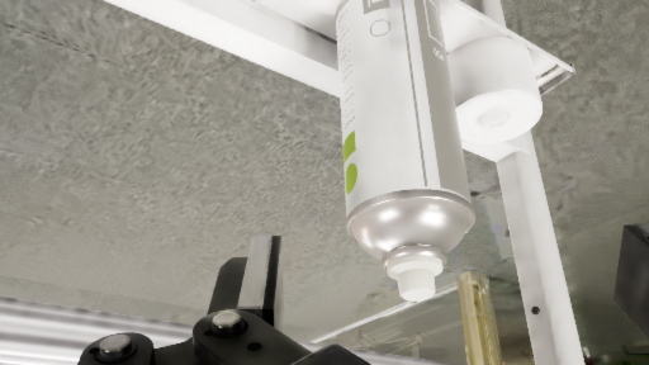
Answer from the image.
- Give the depth of pixel (479, 203) relative to the camera. Roughly is fine.
- 2.1 metres.
- Find the distance between pixel (143, 75) and the camera. Roughly is fine.
- 1.4 metres.
- Pixel (152, 0) is how far from the camera? Roughly is fine.
- 0.3 metres.
- how far pixel (323, 181) from pixel (152, 0)
Roughly is fine.
- 1.6 metres.
- Which of these two is further from the camera: pixel (56, 131), pixel (81, 43)?
- Pixel (56, 131).
- Depth ordering question: pixel (38, 19) in front of pixel (323, 181) relative to the camera? Answer yes or no.
- Yes.
- distance from pixel (143, 75) to pixel (479, 203)? Roughly is fine.
- 1.2 metres.
